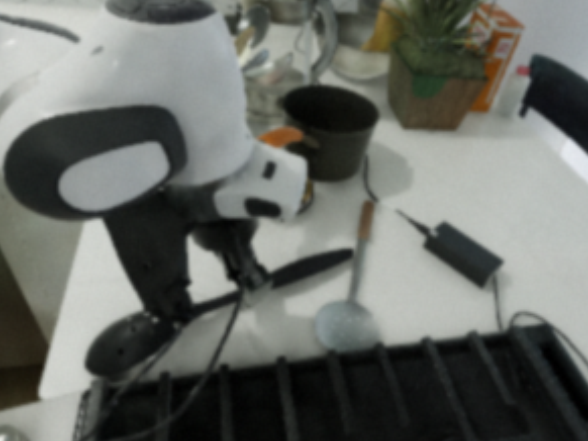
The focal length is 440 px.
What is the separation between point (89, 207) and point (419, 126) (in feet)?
2.56

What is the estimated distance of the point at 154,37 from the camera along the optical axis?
27.3 centimetres

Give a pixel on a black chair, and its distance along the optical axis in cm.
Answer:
(570,94), 116.8 cm

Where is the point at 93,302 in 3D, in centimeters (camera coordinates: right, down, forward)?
(-23.9, 9.9, 55.9)

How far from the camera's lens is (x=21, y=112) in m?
0.28

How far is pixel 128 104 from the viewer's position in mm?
288

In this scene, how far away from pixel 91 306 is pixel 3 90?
32.4 centimetres

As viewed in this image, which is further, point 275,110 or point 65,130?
point 275,110

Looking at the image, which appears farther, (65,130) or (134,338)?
(134,338)

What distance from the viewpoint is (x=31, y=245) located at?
101.4cm

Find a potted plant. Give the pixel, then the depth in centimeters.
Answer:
(427, 73), 83.6 centimeters

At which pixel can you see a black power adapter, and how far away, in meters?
(453, 247), 0.634 meters

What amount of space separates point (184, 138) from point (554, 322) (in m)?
0.56

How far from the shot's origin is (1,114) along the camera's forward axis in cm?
28.5

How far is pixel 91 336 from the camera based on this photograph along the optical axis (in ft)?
1.72

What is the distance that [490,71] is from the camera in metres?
0.96

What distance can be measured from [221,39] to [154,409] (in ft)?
1.24

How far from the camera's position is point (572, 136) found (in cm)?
117.0

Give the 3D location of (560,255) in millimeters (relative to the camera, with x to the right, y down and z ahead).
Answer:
(443, 57, 687)
